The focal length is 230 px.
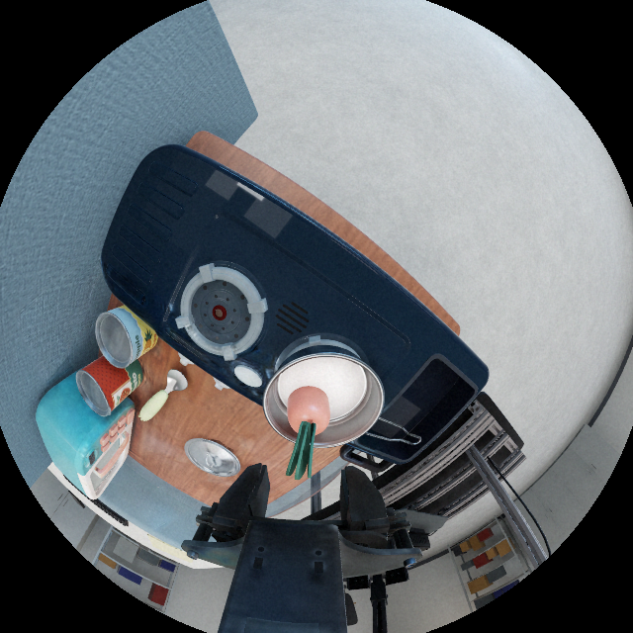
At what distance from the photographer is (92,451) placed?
15.2 centimetres

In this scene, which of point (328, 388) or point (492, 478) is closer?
point (328, 388)

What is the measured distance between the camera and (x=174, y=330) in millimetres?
196

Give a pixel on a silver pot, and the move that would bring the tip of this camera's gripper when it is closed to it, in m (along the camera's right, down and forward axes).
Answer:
[366, 393], offset (0.054, -0.027, 0.087)

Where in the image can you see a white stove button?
(246, 375)

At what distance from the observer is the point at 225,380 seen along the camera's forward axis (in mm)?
209

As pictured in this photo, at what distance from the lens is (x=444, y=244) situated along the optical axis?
87.6cm

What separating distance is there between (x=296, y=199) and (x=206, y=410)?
0.927ft

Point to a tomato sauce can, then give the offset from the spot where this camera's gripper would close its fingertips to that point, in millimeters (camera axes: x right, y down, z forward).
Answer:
[91, 383], offset (-265, -17, 60)

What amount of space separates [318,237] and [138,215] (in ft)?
0.58

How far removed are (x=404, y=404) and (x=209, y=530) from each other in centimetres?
25.4

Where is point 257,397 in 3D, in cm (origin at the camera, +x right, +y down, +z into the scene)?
(-5.8, 8.0, 21.4)

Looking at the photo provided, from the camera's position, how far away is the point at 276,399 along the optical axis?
199 millimetres

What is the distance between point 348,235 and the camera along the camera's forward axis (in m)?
0.22

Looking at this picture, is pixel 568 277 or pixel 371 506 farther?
pixel 568 277

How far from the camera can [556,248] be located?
33.89 inches

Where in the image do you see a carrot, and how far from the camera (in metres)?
(302, 410), 0.169 metres

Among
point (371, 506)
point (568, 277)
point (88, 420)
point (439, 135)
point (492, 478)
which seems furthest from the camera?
point (568, 277)

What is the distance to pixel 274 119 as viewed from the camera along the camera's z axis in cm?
71.6

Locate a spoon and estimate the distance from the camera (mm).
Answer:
[179,384], 257 mm

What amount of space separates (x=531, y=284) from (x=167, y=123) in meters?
1.62

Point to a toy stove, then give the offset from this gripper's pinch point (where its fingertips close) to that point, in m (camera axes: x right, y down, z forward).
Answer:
(225,297), offset (-0.070, -0.114, 0.070)

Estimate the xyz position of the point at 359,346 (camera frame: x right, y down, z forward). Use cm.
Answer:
(3.9, 2.7, 20.3)
